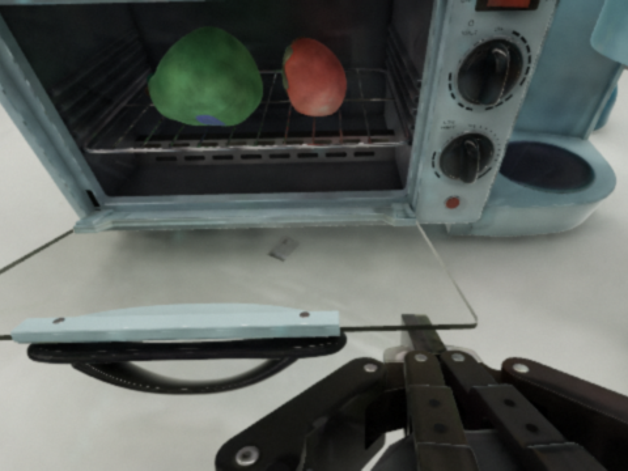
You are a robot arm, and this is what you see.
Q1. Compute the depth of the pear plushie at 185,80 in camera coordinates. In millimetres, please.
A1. 242 mm

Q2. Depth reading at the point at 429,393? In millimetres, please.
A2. 93 mm

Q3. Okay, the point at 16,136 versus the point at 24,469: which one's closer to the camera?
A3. The point at 24,469

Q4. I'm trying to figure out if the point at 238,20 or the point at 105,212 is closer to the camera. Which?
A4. The point at 105,212

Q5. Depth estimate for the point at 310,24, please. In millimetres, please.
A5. 334 mm

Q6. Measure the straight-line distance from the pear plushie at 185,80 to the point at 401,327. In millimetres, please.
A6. 210 mm

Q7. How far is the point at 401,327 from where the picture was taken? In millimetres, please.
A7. 142 mm

